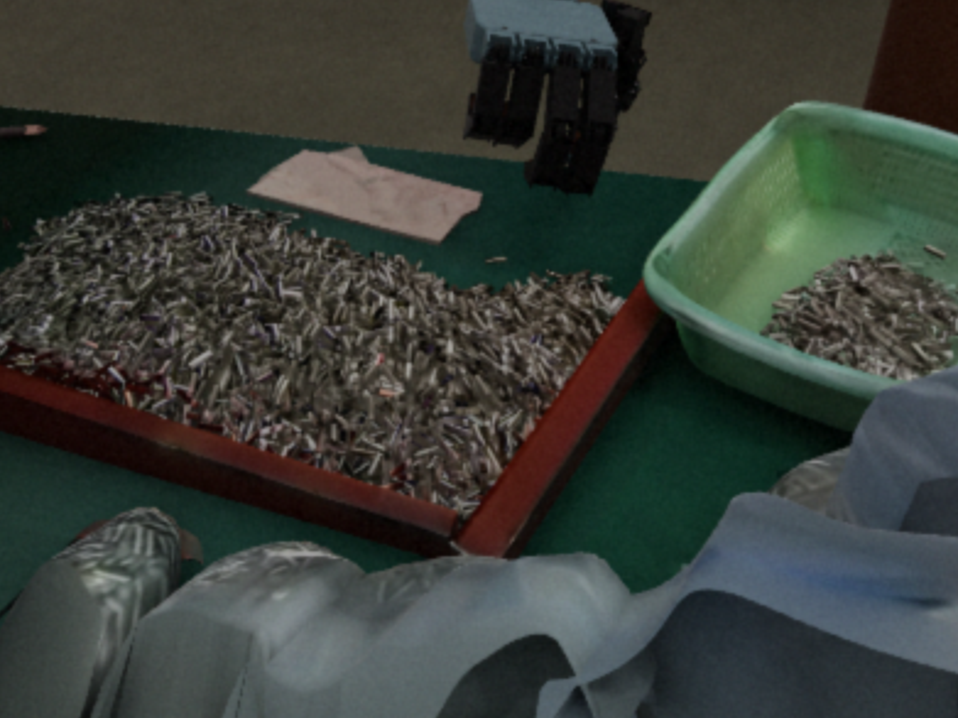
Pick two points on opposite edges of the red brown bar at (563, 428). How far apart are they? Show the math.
Real size ≈ 3.8 cm
Opposite edges: (544, 414), (590, 447)
Size in the image = sqrt((590 - 544)^2 + (447 - 414)^2) = 57 px
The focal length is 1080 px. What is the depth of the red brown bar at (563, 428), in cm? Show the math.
Distance = focal length * real size / size in the image = 1080 * 3.8 / 57 = 72.0 cm
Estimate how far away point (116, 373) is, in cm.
73.9
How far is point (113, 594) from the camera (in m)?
0.60
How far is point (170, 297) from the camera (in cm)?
78.6
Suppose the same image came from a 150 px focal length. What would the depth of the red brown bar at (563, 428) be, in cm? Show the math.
Distance = focal length * real size / size in the image = 150 * 3.8 / 57 = 10.0 cm
